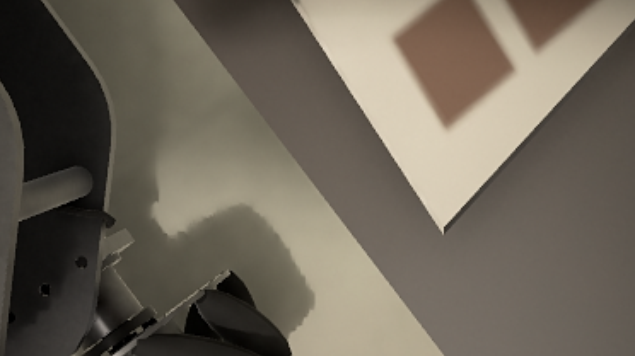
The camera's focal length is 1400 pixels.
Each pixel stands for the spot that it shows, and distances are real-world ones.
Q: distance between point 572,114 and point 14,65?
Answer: The vector from point 572,114 to point 14,65 has a length of 72.8 centimetres.
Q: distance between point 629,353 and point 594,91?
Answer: The vector from point 629,353 to point 594,91 has a length of 4.0 centimetres.
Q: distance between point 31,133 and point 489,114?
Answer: The vector from point 31,133 to point 489,114 has a length of 72.4 centimetres.
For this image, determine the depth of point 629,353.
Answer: From the viewpoint of this photo, point 629,353 is 21.0 centimetres away.
